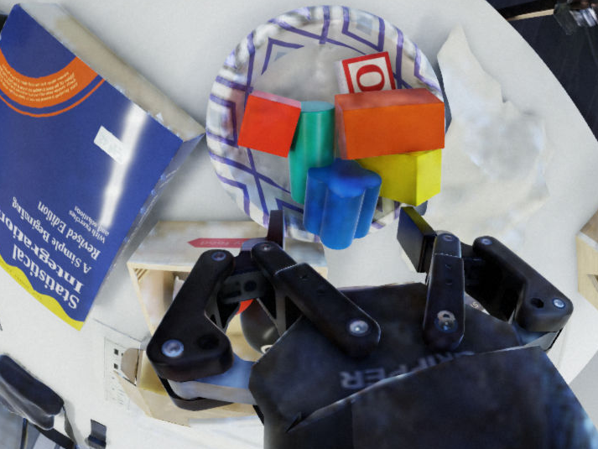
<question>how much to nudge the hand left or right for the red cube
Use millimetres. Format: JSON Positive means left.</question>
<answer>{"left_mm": 41}</answer>
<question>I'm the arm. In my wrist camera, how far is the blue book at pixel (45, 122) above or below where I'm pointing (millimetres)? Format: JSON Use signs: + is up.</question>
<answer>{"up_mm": 66}</answer>
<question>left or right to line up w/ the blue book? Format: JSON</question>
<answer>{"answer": "left"}</answer>
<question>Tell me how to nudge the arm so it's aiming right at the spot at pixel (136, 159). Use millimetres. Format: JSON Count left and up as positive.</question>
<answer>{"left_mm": 123, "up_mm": 36}</answer>
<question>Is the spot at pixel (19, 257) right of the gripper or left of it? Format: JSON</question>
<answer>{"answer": "left"}</answer>
